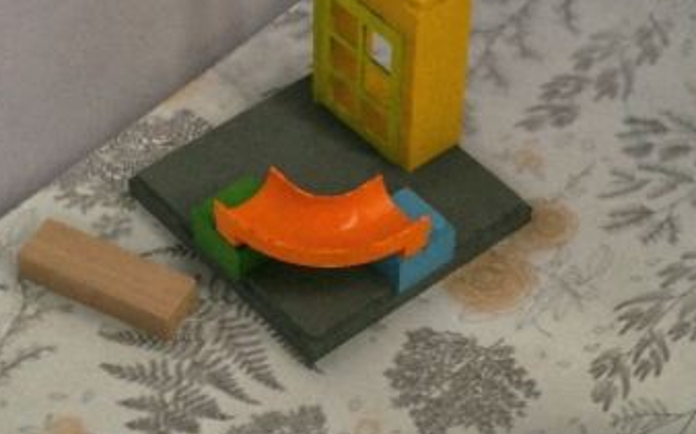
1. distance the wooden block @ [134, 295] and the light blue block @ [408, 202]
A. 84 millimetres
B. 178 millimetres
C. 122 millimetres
C
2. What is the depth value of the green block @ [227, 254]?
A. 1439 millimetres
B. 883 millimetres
B
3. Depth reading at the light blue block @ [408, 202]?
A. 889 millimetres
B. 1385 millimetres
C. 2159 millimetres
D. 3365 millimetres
A
